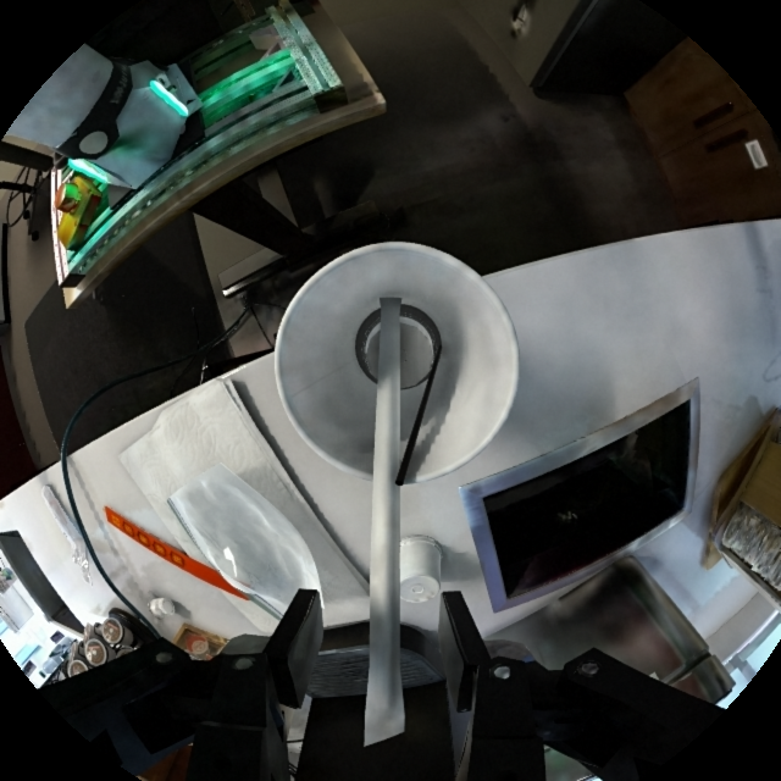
Are my finger tips less than 50 cm off from the clear zip bag @ 219,509? Write 1 for yes and 0 for no. 1
How far must the end effector travel sideways and vertically to aim directly at the paper cup @ 441,286 (centimetres)? Leave out the unit. Positive means left and up. [-2.6, 12.4]
Which direction along each gripper axis, and how far, to get the fingertips on the black stirrer @ 426,394 (centimetres)? Leave out the unit. Positive means left and up and forward. [-2.2, 8.0, 6.3]
What is the projected distance from the fingertips to the paper cup @ 441,286 along the approach direction (centimetres)? Leave out the unit. 3.1
Along the tool's pointing axis, how far past the tip is the surface at 657,587 (centimetres)? Leave out the unit. 12.9
